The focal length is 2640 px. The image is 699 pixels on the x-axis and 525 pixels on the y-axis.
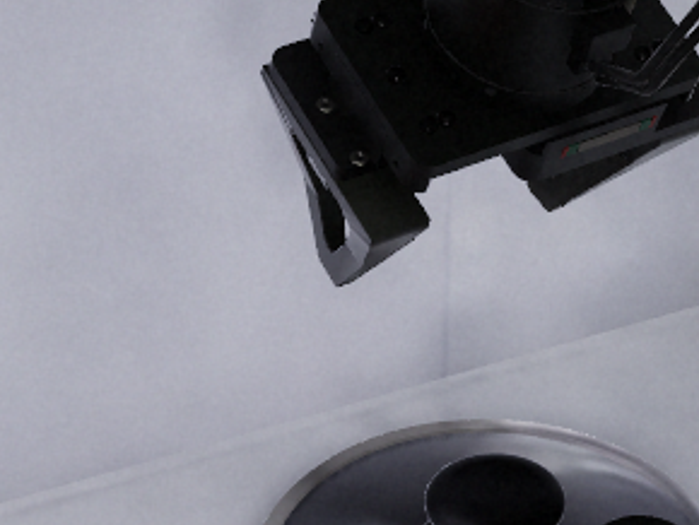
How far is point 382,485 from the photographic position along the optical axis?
1.090 m

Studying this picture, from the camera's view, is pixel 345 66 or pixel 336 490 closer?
pixel 345 66

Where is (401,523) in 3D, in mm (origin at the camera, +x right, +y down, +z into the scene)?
(21, 105, 1065)

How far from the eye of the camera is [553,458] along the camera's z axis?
1107 millimetres

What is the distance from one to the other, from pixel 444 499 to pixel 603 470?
4.16 inches

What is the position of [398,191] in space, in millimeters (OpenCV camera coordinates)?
(14, -21, 766)

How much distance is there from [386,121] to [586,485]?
0.379 meters

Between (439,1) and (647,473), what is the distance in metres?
0.406

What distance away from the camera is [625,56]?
2.548 ft

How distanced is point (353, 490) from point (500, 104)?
1.207ft

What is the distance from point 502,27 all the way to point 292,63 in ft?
0.250

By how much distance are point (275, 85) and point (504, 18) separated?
0.278ft

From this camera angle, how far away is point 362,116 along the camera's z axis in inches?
29.83

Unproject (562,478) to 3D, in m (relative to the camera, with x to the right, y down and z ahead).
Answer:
(0.088, 0.089, 1.093)

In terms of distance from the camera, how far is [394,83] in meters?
0.754

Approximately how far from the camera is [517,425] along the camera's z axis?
113.0 cm

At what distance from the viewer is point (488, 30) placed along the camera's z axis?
73.2cm

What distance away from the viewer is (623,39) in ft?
2.391

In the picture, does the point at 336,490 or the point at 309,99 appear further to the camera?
the point at 336,490

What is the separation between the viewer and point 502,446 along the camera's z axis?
1.115 meters
